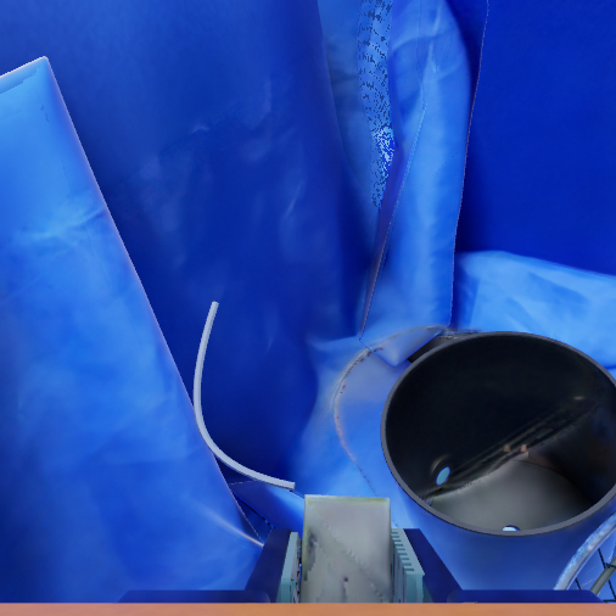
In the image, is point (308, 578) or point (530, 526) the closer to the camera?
point (308, 578)

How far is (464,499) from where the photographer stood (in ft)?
1.212

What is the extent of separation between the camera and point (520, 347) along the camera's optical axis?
1.025 feet

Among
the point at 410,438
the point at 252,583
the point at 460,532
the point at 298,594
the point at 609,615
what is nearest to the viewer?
the point at 609,615

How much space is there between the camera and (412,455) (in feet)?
1.094

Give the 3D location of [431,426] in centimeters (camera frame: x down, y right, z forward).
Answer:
(6.5, 6.7, 34.2)

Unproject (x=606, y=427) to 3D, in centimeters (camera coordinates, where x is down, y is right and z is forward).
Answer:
(5.7, 14.1, 29.5)

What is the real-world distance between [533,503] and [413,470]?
7.9 cm

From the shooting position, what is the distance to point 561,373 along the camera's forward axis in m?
0.308

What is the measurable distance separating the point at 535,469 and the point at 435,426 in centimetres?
7.7

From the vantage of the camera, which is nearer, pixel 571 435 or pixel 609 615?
pixel 609 615

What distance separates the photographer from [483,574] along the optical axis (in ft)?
0.887

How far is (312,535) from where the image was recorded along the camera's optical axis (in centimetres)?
17.6

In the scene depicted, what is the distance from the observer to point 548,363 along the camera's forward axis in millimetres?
310

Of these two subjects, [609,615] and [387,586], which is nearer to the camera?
[609,615]

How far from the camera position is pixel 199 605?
96 millimetres

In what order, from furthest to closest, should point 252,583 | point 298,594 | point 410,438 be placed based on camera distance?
point 410,438, point 298,594, point 252,583

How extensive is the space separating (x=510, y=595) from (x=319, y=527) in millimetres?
77

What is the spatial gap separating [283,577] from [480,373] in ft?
0.702

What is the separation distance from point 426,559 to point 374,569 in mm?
26

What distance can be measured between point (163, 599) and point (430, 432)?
0.255 meters

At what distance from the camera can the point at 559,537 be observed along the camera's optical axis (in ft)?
0.786

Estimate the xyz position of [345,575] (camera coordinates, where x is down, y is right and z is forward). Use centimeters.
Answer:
(7.3, 1.0, 17.2)
